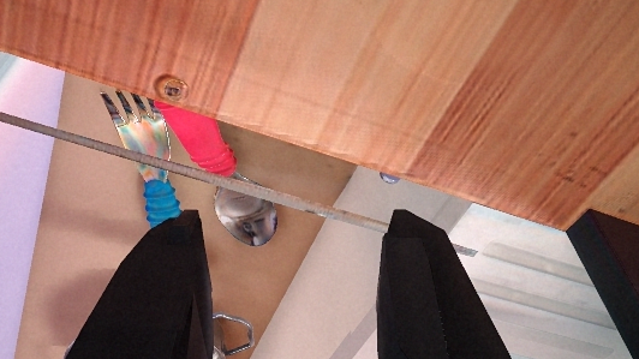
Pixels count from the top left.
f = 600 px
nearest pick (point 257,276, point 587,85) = Point 587,85.
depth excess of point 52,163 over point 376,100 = 140 millimetres.
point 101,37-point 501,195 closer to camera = Point 101,37.
